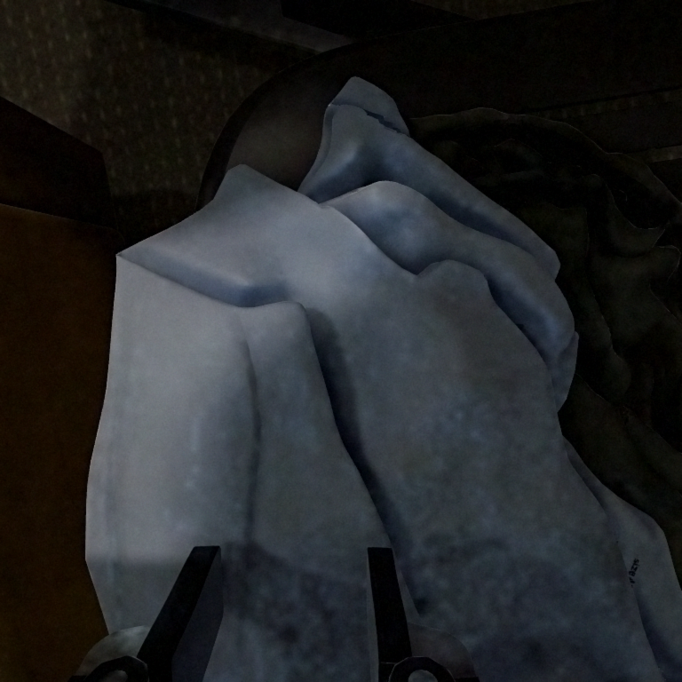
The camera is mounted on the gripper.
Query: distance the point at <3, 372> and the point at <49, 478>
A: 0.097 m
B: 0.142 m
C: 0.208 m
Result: A
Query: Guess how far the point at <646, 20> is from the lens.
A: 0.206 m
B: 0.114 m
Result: A
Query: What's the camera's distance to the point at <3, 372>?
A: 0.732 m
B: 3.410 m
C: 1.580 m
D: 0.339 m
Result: D
